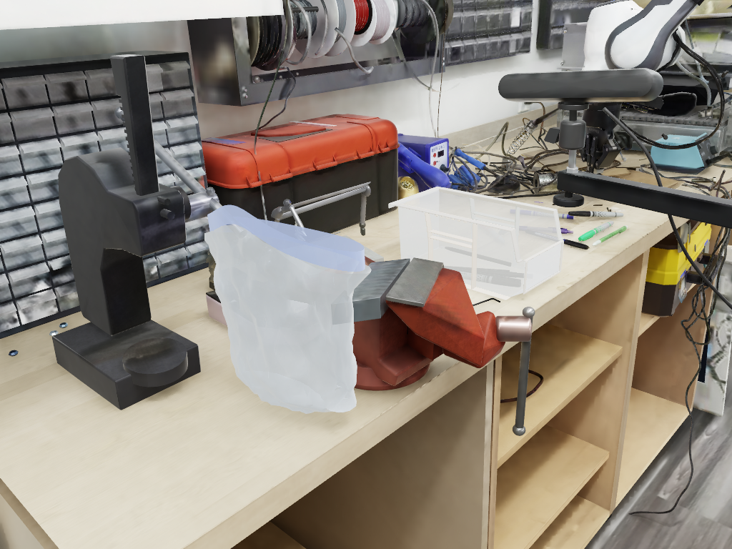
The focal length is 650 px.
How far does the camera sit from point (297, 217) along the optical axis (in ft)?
3.500

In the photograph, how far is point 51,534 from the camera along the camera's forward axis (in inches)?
24.51

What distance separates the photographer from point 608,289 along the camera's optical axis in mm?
1499

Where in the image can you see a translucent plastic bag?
(303, 324)

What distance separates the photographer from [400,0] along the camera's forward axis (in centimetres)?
148.0

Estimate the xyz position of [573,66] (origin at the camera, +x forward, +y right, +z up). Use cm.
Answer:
(221.1, 71.1, 71.4)

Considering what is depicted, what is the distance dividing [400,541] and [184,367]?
0.720 m

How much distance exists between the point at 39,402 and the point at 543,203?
3.798ft

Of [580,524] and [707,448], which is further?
[707,448]

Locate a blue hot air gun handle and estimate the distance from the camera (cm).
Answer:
[432,171], 152.7 cm

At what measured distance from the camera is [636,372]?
2.185 meters

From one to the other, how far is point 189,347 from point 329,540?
862mm

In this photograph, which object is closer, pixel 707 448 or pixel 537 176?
pixel 537 176

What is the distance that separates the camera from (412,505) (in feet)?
4.130

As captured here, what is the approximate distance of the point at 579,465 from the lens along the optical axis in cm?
158.6

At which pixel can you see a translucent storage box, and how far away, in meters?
(436, 224), 1.125 meters

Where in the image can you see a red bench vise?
[388,312]

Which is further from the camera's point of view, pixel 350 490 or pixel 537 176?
pixel 537 176

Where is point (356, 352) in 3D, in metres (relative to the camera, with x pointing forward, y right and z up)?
(0.839, -0.013, -0.101)

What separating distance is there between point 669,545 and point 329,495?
38.67 inches

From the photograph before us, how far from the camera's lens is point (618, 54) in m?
1.130
